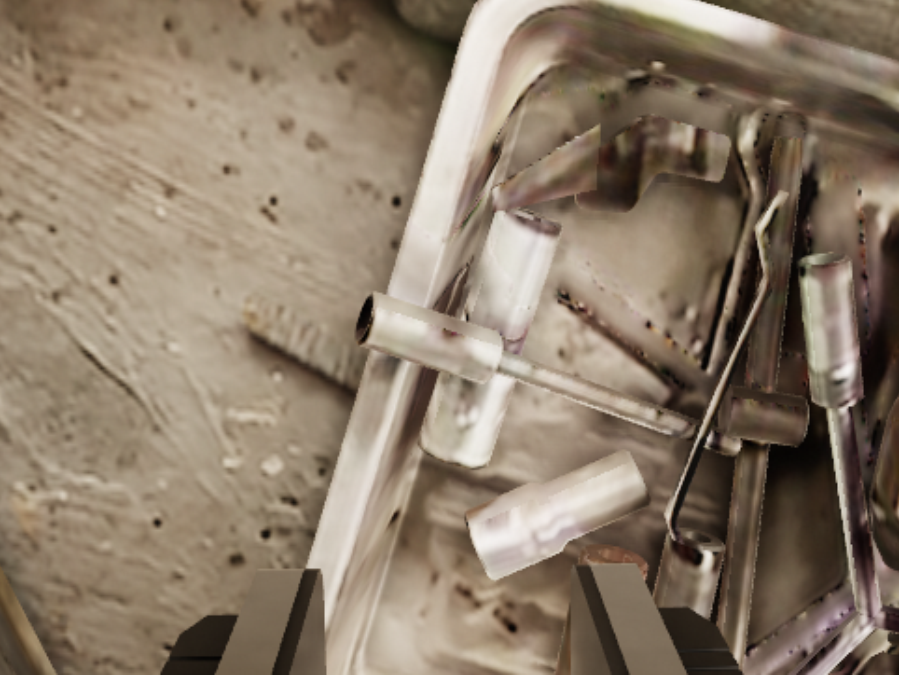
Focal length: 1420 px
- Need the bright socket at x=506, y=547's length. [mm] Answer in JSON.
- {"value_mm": 62}
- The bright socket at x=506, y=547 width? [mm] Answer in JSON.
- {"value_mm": 21}
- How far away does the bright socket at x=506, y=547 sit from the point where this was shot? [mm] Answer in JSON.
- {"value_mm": 490}
